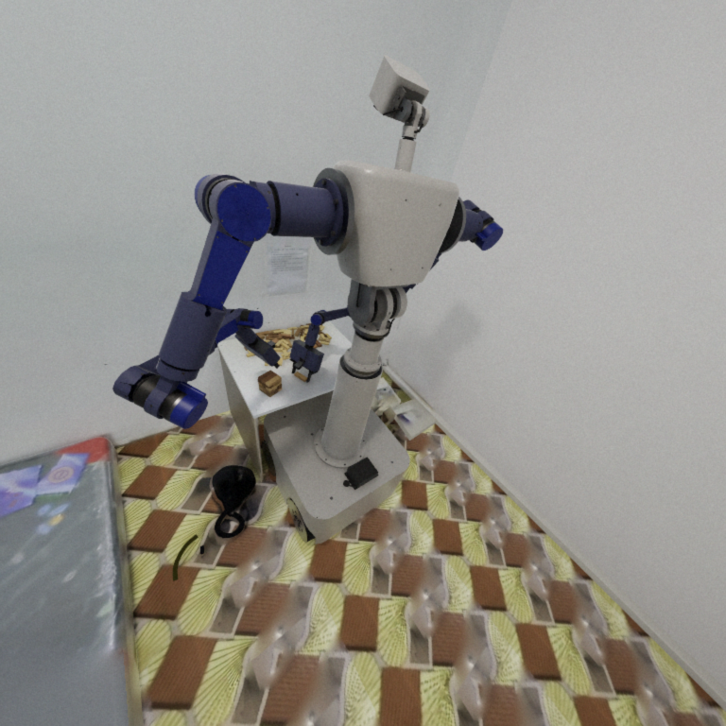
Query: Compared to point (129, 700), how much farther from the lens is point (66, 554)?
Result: 185mm
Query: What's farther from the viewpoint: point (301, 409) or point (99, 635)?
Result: point (301, 409)
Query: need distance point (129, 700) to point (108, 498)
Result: 643mm
